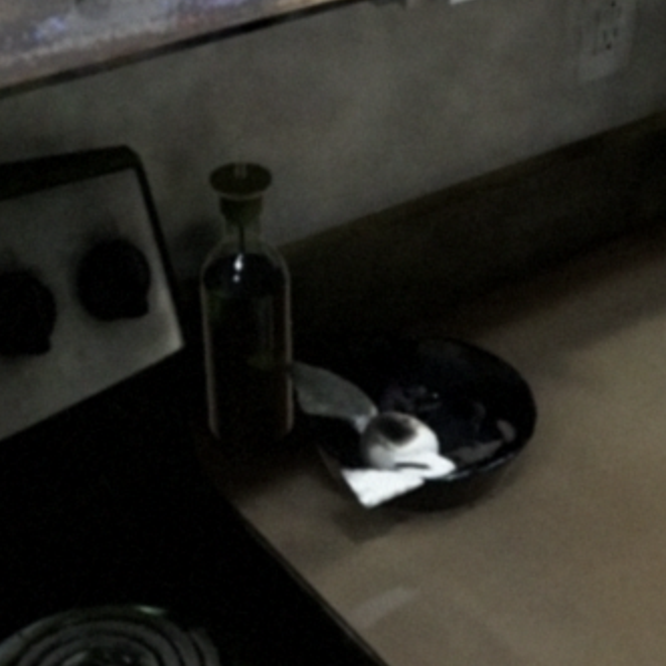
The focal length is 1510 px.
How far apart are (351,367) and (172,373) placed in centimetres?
16.0

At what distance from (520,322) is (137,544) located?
40.4cm

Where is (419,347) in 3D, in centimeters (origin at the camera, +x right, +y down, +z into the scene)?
(6.9, 1.1, 120.0)

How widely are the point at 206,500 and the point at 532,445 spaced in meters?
0.26

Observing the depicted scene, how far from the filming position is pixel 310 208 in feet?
3.96

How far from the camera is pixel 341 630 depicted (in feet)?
3.31

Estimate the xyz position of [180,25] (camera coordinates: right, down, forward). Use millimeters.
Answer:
(-57, -116, 579)

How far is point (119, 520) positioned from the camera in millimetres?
1098

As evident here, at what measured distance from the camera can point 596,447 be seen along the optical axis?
3.830 ft

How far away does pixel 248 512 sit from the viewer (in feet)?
3.64

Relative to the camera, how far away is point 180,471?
1125mm

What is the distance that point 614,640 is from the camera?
1002 millimetres

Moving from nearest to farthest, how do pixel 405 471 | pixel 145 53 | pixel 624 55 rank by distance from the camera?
pixel 145 53 < pixel 405 471 < pixel 624 55

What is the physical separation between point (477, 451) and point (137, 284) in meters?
0.30

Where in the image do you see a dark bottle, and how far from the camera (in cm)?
(252,379), 113.1 cm

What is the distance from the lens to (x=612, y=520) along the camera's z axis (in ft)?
3.61

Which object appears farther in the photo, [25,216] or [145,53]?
[25,216]

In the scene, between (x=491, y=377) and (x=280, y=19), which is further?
(x=491, y=377)
